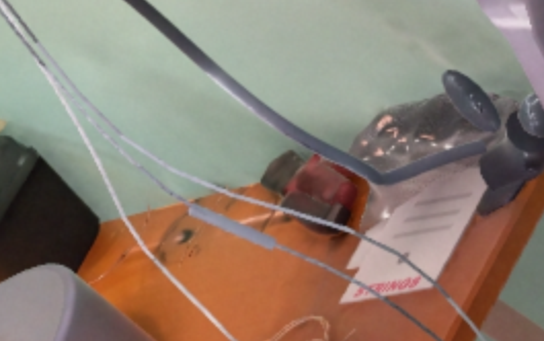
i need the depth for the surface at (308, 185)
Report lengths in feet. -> 8.0 feet.
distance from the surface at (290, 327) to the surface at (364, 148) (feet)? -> 0.4 feet.
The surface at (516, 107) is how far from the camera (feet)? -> 7.4 feet.
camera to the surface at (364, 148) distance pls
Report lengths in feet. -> 7.7 feet.
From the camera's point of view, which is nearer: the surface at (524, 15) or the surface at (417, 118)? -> The surface at (524, 15).
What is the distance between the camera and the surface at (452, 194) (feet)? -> 7.5 feet.
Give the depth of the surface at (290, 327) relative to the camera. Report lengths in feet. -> 7.7 feet.
